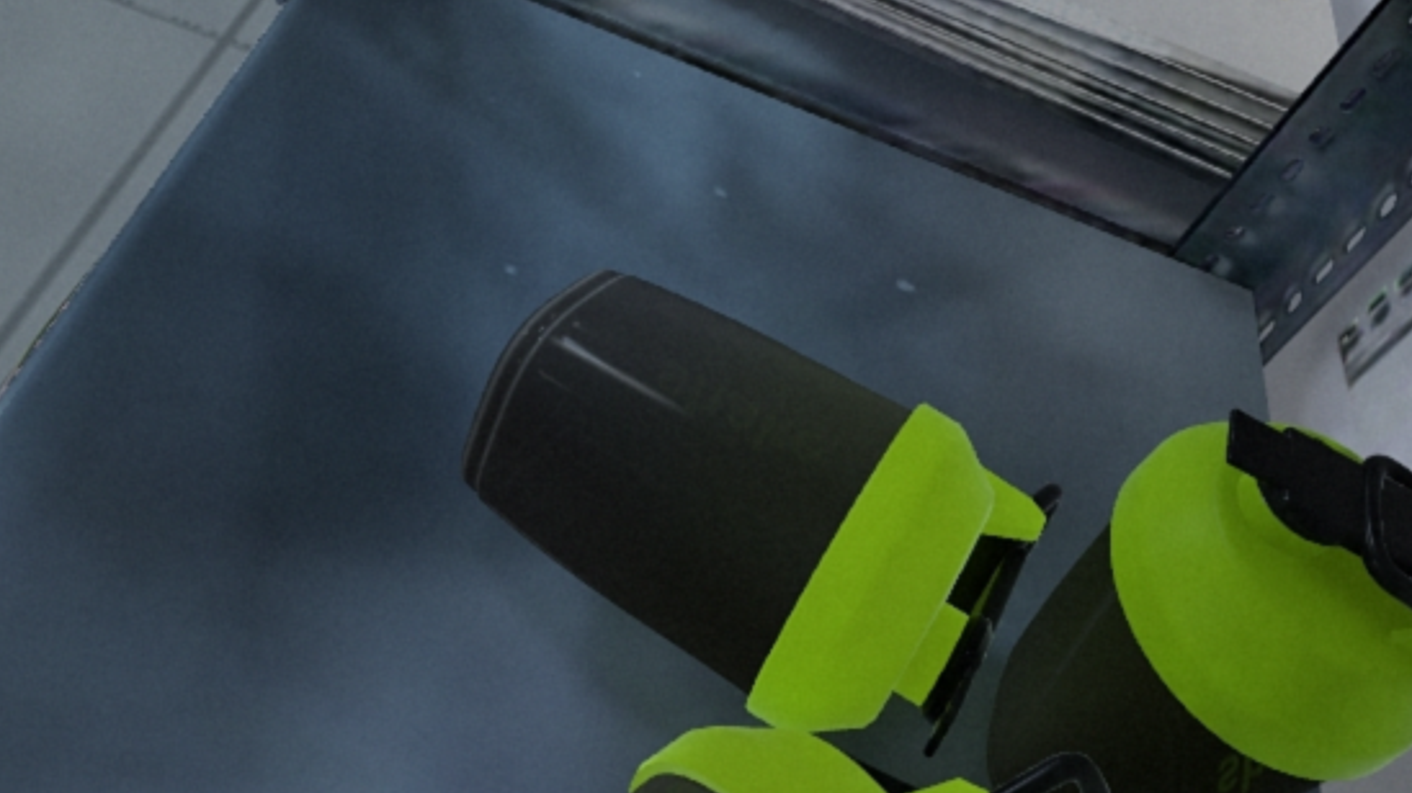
What's the grasp width for the green lid shaker bottle at (668, 408) in millimeters? Leave out the unit.
Answer:
92
